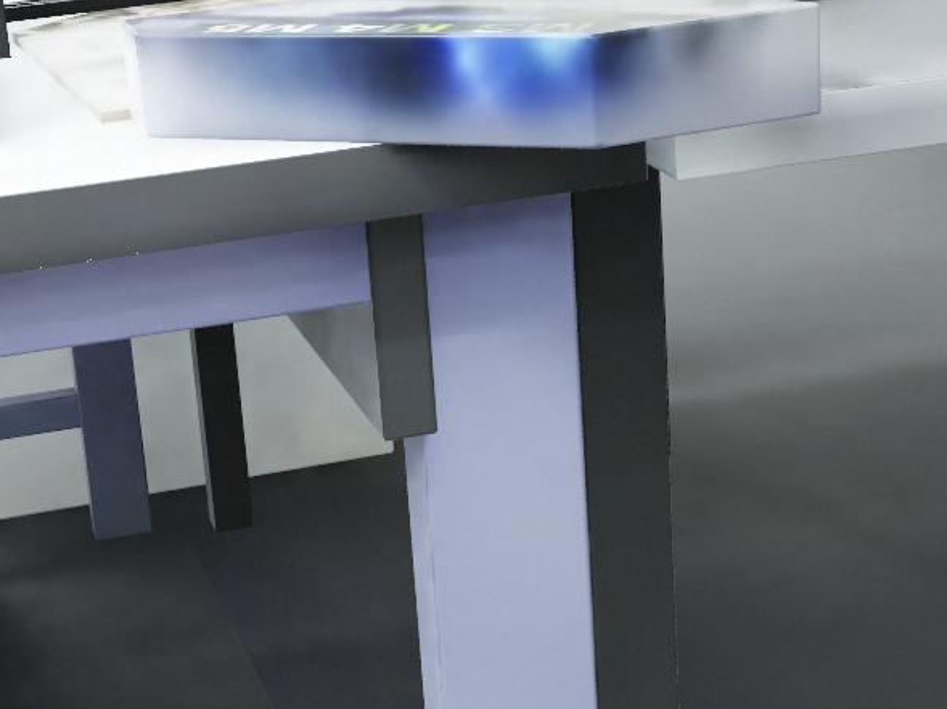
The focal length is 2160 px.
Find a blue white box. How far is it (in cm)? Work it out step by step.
Location: (248, 74)
Opposite edges: (128, 85), (819, 61)
Apparent size = √((819 − 128)² + (85 − 61)²) = 691 px
Physical size ≈ 28.7 cm
Depth = focal length × physical size ÷ apparent size = 2160 × 28.7 ÷ 691 = 89.7 cm
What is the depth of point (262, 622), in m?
2.519
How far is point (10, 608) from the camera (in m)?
2.612
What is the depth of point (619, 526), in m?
1.219
